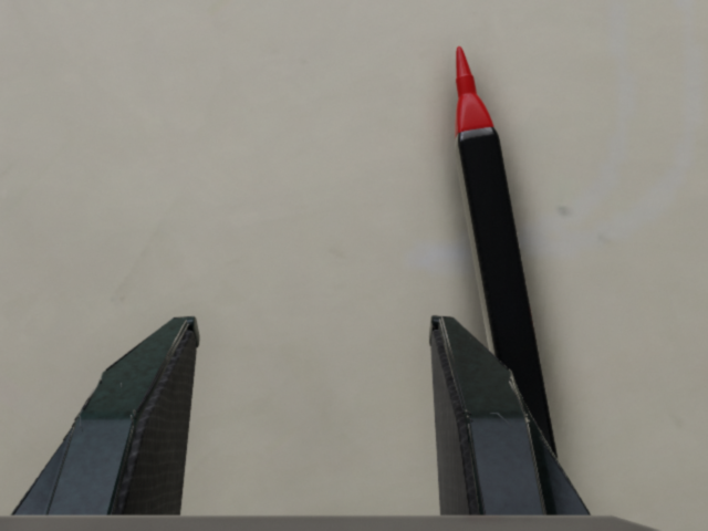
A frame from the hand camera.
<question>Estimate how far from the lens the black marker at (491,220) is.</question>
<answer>17.8 cm</answer>
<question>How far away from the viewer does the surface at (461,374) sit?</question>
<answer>10.5 cm</answer>
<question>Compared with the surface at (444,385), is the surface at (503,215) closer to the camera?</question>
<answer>no</answer>
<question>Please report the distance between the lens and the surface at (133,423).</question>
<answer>9.5 cm</answer>
